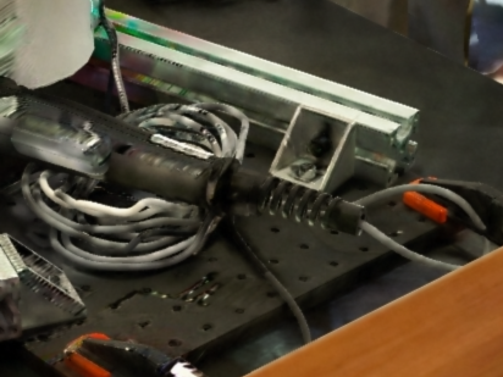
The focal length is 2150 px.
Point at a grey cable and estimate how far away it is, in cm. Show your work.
Location: (154, 233)
Endpoints: (29, 206), (195, 250)
Size in the image = √((195 - 29)² + (250 - 206)²) = 172 px
True size ≈ 10.0 cm
Distance from the camera = focal length × true size / size in the image = 2150 × 10.0 / 172 = 125.0 cm
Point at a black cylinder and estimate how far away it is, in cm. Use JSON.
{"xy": [220, 182], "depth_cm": 125.0}
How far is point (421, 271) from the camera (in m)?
1.29
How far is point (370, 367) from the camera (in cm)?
113.1
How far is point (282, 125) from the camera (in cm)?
138.1
